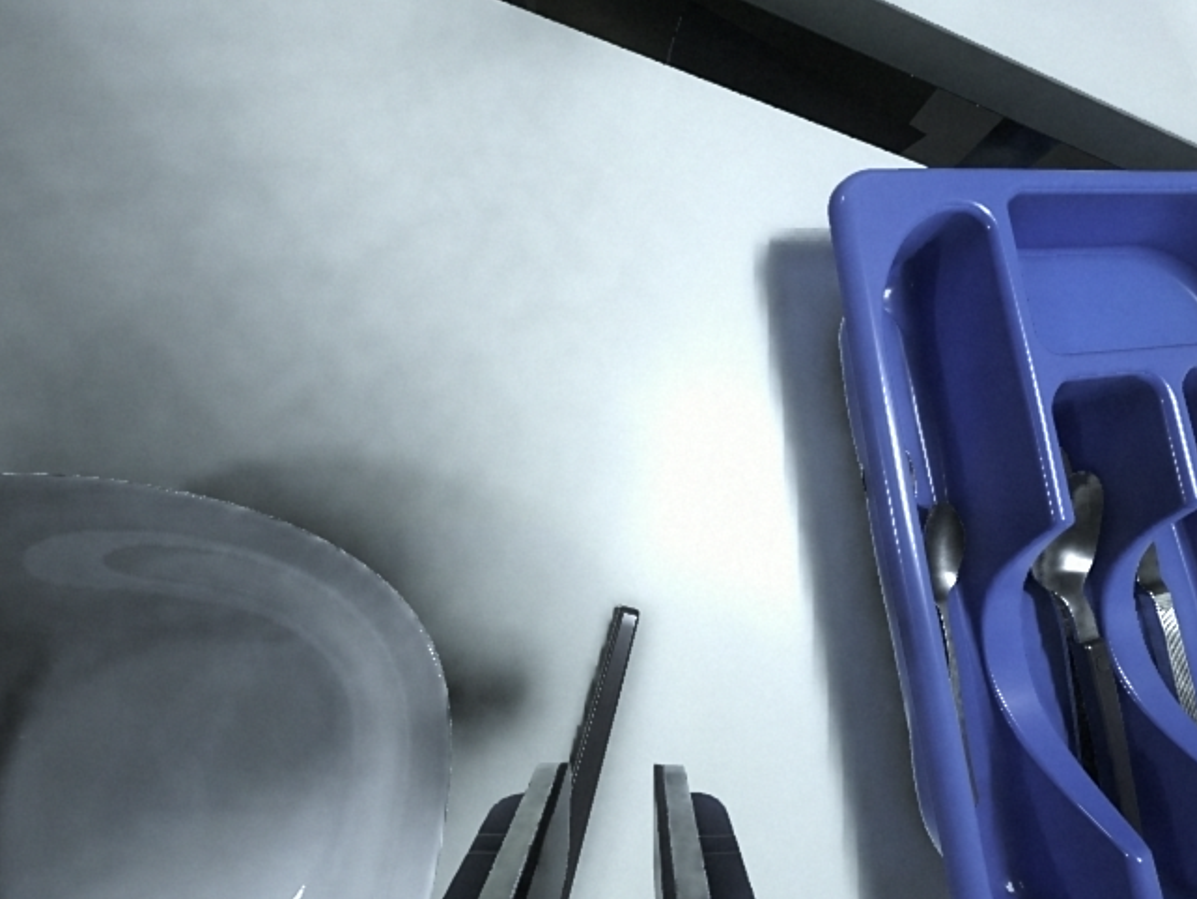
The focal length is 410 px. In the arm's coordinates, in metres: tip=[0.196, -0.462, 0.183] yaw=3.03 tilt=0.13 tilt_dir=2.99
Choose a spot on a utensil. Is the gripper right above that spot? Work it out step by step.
Utensil: pixel (1061, 612)
Spot straight below the gripper: (602, 662)
Gap right in the image ≈ 0.217 m
Gap up in the image ≈ 0.017 m
Image right, in the arm's axes = (cos(yaw), sin(yaw)) = (cos(3.03), sin(3.03)) = (-0.994, 0.111)
Image up, in the arm's axes = (-sin(yaw), cos(yaw)) = (-0.111, -0.994)
Move = gap right × image right + gap up × image up = 0.217 × (-0.994, 0.111) + 0.017 × (-0.111, -0.994) = (-0.218, 0.007) m
Target = tip + move = (0.196, -0.462) + (-0.218, 0.007) = (-0.022, -0.455) m
Length of the move = √((-0.218)² + 0.007²) = 0.218 m
Lined up (within 0.02 m)? 0.218 ≥ 0.02, so no
